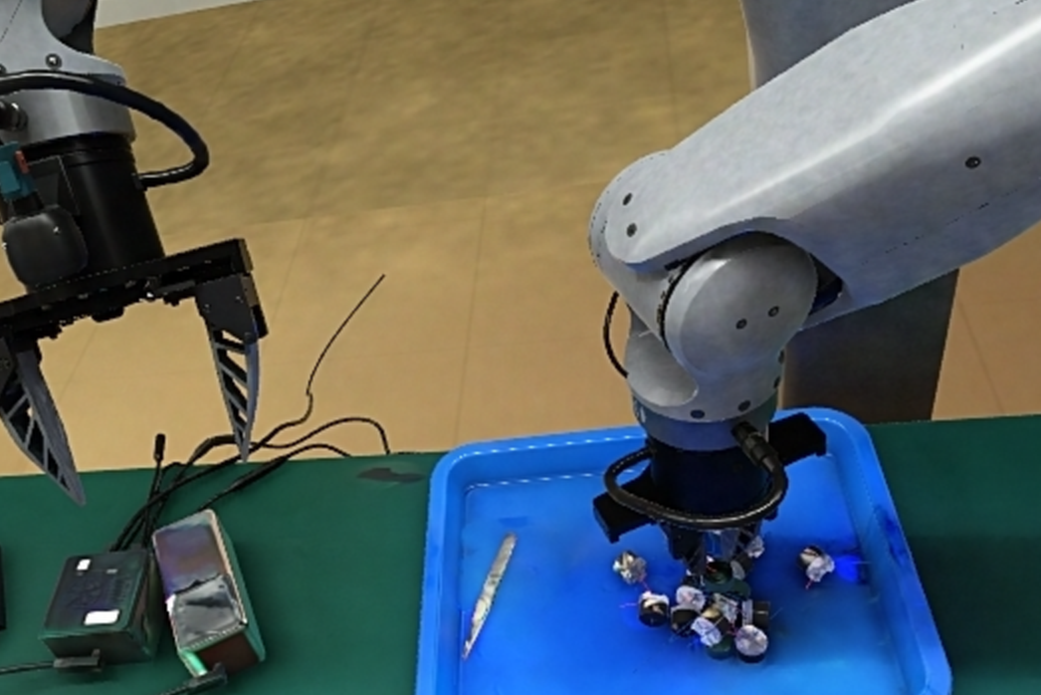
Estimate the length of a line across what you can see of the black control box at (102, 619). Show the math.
Actual size ≈ 9.0 cm
Edge pixels: (91, 553), (110, 664)
Apparent size = sqrt((110 - 91)^2 + (664 - 553)^2) = 113 px
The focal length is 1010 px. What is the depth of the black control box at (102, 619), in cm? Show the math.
Distance = focal length * actual size / apparent size = 1010 * 9.0 / 113 = 80.4 cm
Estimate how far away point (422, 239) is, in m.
2.43
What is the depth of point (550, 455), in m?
0.81
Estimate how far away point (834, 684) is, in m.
0.65
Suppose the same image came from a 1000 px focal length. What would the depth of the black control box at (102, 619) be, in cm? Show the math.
Distance = focal length * actual size / apparent size = 1000 * 9.0 / 113 = 79.6 cm
